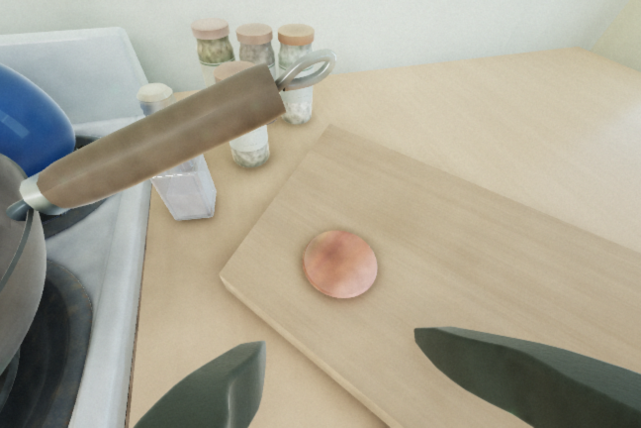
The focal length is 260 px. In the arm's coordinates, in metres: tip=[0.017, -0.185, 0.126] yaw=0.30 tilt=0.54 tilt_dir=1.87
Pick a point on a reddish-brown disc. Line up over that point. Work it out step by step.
Reddish-brown disc: at (327, 270)
Where the gripper would land: (333, 357)
Gap right in the picture ≈ 0.005 m, after correcting for the viewing angle (in raw pixels, the point is left of the landing spot)
Gap up in the picture ≈ 0.060 m
Picture right, in the arm's axes = (cos(yaw), sin(yaw)) = (cos(0.30), sin(0.30)) = (0.955, 0.296)
Picture up, in the arm's axes = (-sin(yaw), cos(yaw)) = (-0.296, 0.955)
Move = gap right · picture right + gap up · picture up = 0.005 · (0.955, 0.296) + 0.060 · (-0.296, 0.955) = (-0.013, 0.059) m
Target = tip + move = (0.017, -0.185) + (-0.013, 0.059) = (0.004, -0.126) m
Distance to move = √((-0.013)² + 0.059²) = 0.060 m
Lined up to begin with (within 0.02 m)? 0.060 ≥ 0.02, so no
